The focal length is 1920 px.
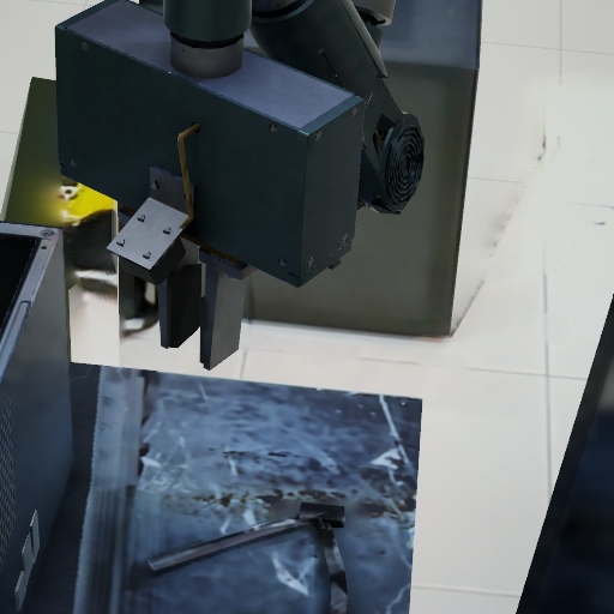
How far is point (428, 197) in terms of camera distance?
2579 millimetres

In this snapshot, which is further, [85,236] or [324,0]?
[85,236]

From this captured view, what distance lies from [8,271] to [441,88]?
1.346 meters

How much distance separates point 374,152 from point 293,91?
20.9 cm

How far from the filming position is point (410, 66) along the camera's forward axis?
95.92 inches

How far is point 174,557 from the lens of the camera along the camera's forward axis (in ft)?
3.969

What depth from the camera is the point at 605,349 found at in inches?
36.59

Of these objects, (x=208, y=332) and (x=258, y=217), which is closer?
(x=258, y=217)

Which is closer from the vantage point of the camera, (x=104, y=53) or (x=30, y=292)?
(x=104, y=53)

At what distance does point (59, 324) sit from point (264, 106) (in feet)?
1.189

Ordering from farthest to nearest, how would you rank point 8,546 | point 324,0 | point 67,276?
point 67,276
point 8,546
point 324,0

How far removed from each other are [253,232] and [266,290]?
6.049 ft

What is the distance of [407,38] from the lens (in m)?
2.480

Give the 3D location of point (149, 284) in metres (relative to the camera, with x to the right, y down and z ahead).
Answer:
(-0.226, -0.032, 2.754)

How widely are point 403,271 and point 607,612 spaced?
1.790 metres

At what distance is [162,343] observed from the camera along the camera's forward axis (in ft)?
3.228

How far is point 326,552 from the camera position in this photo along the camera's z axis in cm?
120.6

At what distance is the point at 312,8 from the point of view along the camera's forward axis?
95.1 cm

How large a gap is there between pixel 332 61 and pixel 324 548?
35.7 centimetres

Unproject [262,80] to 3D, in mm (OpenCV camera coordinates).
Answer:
(-20, -103, 876)

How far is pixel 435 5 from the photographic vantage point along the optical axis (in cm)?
254.9

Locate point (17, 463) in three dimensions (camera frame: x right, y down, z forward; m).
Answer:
(-0.166, 0.090, 1.102)

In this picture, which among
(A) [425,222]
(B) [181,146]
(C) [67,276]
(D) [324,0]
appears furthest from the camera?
(A) [425,222]
